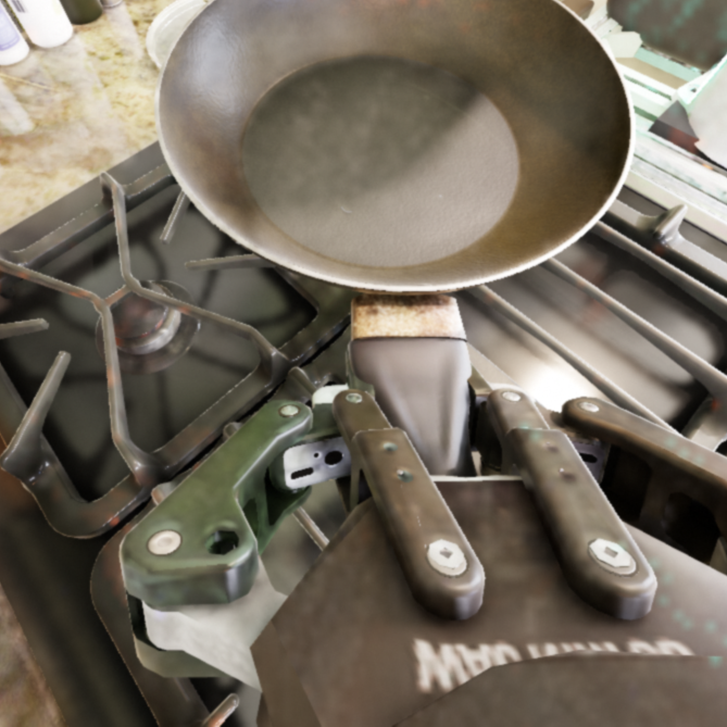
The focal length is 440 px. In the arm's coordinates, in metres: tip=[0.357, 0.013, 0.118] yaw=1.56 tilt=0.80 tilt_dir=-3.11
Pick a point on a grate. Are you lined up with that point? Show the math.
Grate: pixel (702, 427)
Where the gripper would land, going straight down: (374, 443)
Offset right in the image ≈ 0.199 m
Offset up in the image ≈ 0.002 m
Image right, in the arm's axes = (cos(yaw), sin(yaw)) = (cos(1.56), sin(1.56)) = (0.011, 1.000)
Image up, in the arm's axes = (-sin(yaw), cos(yaw)) = (-1.000, 0.011)
Move = offset right · image right + offset up · image up = 0.199 · (0.011, 1.000) + 0.002 · (-1.000, 0.011) = (0.000, 0.199) m
Goal = tip + move = (0.357, 0.013) + (0.000, 0.199) = (0.357, 0.212) m
Distance to move = √(0.000² + 0.199²) = 0.199 m
Lined up (within 0.02 m)? 0.199 ≥ 0.02, so no
